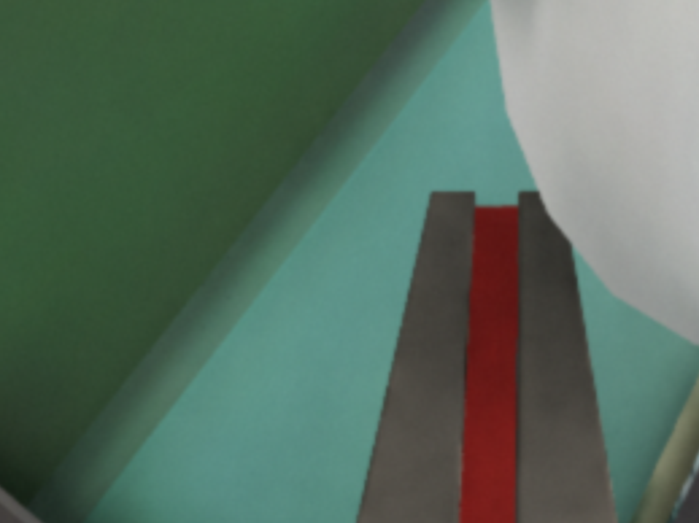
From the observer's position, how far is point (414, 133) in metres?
0.326

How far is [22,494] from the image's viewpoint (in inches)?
12.58

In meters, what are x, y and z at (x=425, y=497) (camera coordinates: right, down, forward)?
(0.006, 0.020, 0.126)

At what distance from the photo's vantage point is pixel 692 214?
0.098 m

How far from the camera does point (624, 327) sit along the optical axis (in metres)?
0.309

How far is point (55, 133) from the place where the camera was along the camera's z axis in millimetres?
340

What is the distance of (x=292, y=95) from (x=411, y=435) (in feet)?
0.695

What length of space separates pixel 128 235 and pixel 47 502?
0.059m

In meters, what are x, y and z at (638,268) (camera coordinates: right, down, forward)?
(0.018, 0.000, 0.094)

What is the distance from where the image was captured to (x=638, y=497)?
30.0cm

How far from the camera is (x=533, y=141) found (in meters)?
0.092

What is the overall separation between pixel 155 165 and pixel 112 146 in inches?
0.43

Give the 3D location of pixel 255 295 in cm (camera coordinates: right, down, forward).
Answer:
(-2.0, 0.7, 32.1)

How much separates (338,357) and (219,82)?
7.0 centimetres

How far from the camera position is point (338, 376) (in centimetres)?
31.4

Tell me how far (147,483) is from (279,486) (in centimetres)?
2.7

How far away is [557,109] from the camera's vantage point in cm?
9.4
